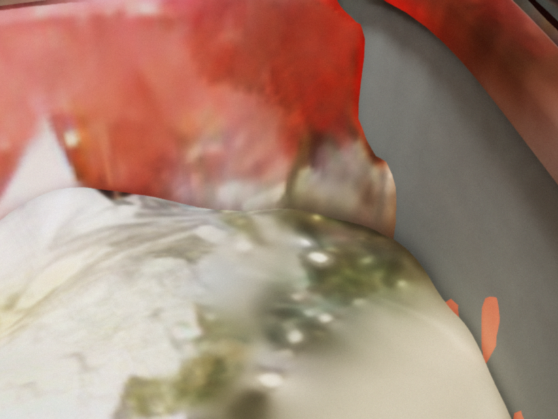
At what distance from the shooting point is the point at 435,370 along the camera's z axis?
227 mm

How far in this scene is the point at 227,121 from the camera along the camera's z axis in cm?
26.9

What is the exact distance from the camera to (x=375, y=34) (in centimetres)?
25.5

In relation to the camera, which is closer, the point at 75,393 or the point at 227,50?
the point at 75,393

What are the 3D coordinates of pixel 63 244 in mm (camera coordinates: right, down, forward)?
(-57, 9, 254)

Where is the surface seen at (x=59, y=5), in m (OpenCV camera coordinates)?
(-0.056, -0.052, 0.244)

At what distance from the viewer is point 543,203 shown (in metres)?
0.202

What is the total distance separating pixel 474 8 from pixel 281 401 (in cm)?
9.7

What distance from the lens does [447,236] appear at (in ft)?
0.826

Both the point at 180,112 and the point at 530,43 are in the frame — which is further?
the point at 180,112

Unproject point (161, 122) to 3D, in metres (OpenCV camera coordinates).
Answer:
(-0.032, -0.024, 0.264)

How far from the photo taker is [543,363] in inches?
8.27

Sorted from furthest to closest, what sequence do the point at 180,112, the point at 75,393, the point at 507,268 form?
the point at 180,112, the point at 507,268, the point at 75,393

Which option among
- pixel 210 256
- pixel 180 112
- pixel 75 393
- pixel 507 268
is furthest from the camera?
pixel 180 112

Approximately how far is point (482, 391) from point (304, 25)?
0.106 metres

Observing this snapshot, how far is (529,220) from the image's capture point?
209mm

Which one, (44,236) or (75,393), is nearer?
(75,393)

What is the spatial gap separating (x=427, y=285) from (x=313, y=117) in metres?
0.057

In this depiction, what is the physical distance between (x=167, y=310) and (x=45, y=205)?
0.062m

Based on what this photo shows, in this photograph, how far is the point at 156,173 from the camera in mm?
271

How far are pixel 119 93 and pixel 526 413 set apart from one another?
133 mm

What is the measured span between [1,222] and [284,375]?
103 millimetres

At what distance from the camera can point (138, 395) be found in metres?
0.202
